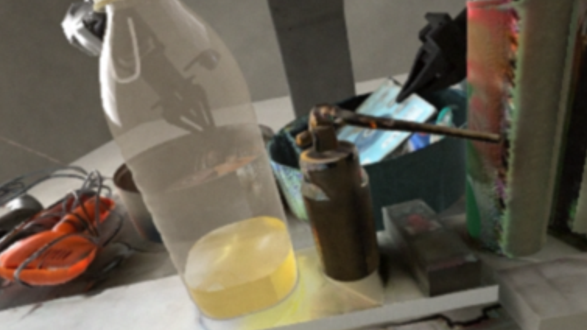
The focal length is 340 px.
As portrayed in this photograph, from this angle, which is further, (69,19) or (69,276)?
(69,19)

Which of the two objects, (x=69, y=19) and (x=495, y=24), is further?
(x=69, y=19)

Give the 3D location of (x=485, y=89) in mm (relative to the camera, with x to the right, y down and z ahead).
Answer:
(142, -54, 265)

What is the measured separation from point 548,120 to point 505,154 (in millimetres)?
35

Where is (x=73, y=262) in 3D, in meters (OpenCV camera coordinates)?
(-0.275, 0.124, 0.407)

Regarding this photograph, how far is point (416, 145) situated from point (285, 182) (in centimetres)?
18.0

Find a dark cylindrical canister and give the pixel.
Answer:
(326,201)

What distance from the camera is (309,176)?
29.0cm

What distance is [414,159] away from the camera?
380 mm

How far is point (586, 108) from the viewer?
0.277 m

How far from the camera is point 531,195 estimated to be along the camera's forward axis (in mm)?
280

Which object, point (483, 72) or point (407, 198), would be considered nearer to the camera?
point (483, 72)

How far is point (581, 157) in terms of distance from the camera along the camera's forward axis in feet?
0.951

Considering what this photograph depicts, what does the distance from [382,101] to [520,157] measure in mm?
285

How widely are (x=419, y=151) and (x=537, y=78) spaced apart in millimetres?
144

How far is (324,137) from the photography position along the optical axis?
0.284 metres

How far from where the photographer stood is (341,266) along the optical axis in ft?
1.028

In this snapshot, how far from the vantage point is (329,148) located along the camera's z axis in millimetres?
287
